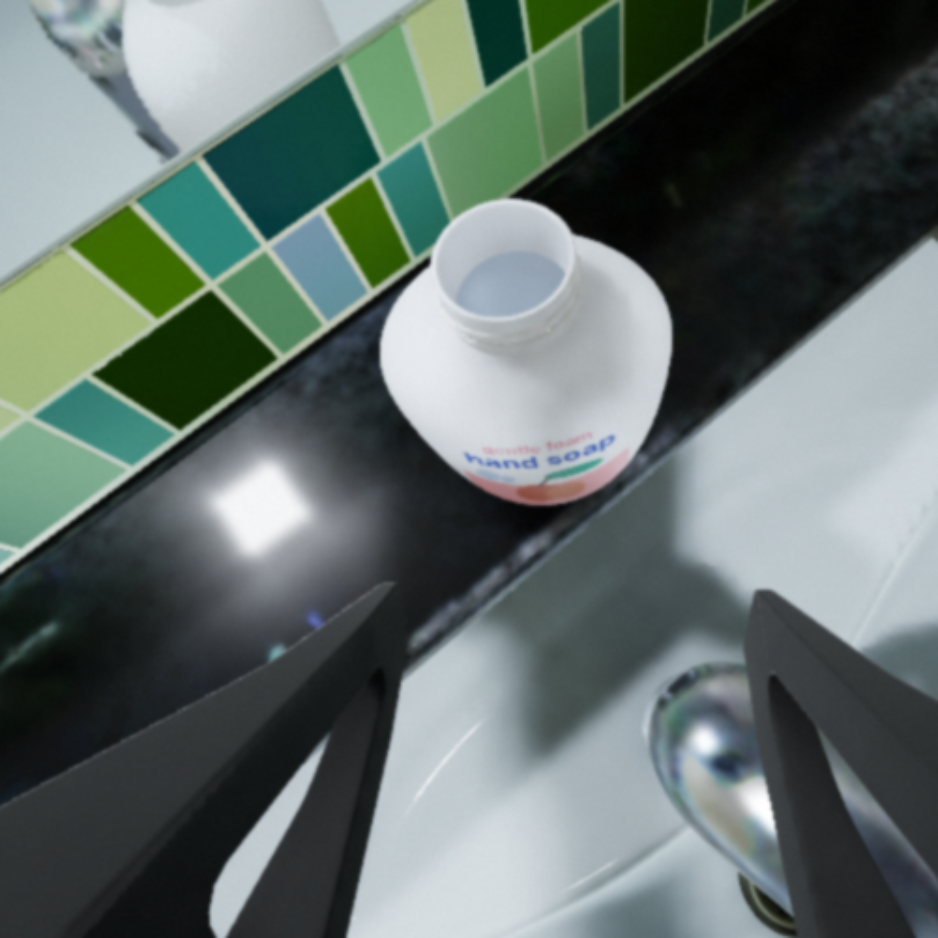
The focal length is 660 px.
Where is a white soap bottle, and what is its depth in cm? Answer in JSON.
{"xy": [588, 349], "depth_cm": 16.6}
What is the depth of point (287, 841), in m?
0.093
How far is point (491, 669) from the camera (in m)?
0.287
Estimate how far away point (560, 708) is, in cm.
29.3
